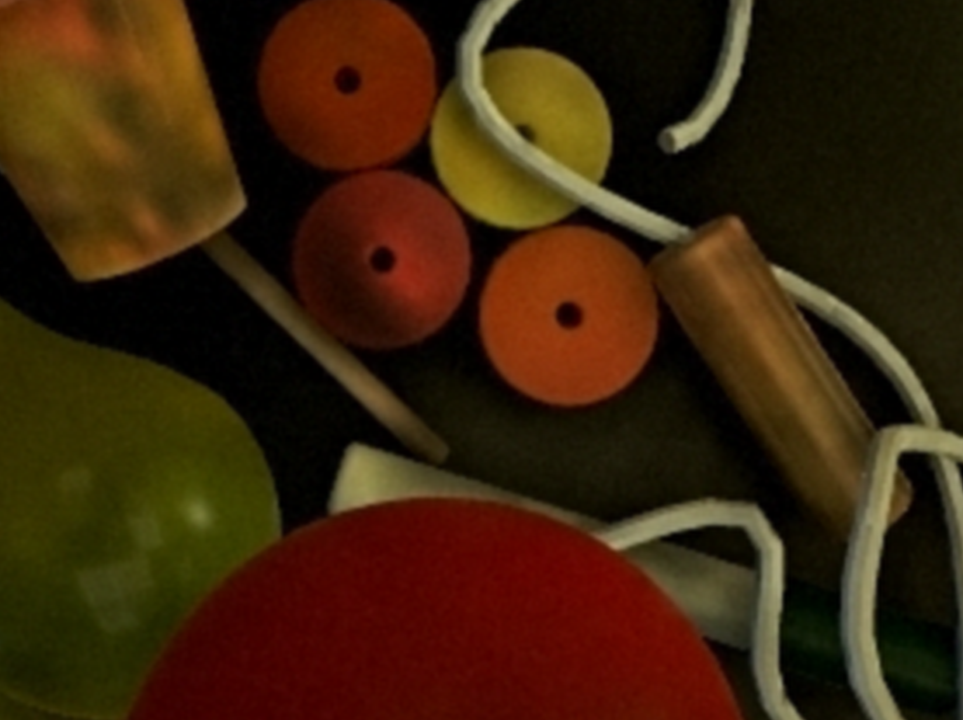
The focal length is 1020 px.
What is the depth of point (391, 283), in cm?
20.3
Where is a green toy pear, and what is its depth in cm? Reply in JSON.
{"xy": [15, 422], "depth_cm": 16.5}
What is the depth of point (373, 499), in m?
0.20
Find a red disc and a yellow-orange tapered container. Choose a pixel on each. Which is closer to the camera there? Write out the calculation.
Red disc: pixel (335, 227), depth ≈ 20.3 cm
Yellow-orange tapered container: pixel (85, 19), depth ≈ 16.0 cm
Depths: 16.0 < 20.3
Answer: yellow-orange tapered container
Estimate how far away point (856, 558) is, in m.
0.17
